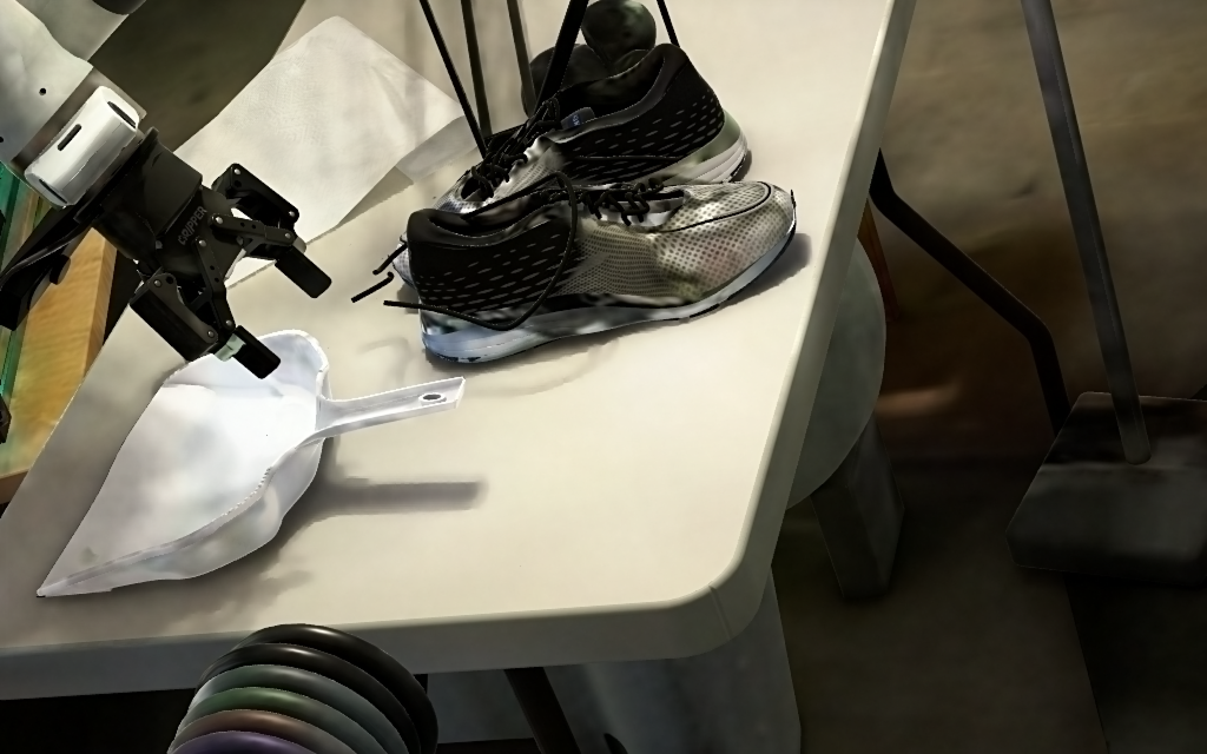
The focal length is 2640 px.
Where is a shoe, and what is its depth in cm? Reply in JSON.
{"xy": [492, 295], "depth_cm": 191.2}
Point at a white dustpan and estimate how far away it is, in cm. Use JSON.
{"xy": [218, 424], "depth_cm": 198.2}
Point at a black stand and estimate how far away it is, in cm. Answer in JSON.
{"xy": [548, 91], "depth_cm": 208.8}
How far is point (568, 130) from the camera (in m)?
1.987
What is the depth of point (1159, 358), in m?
3.090
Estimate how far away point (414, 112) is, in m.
2.216
